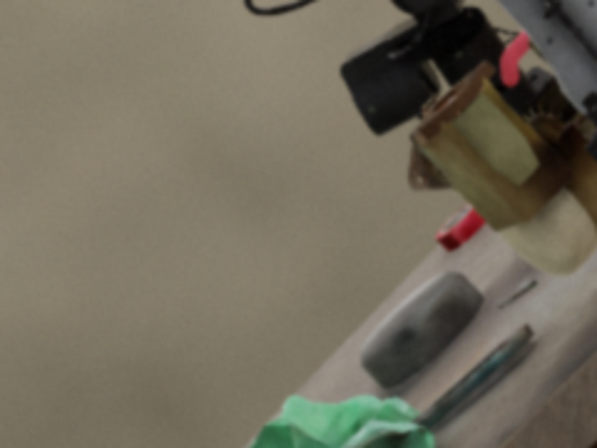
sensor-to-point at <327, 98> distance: 3.3 m.
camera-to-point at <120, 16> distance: 3.3 m.
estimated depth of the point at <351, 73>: 2.1 m.
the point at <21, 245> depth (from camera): 3.2 m.
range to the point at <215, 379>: 3.2 m.
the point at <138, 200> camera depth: 3.2 m.
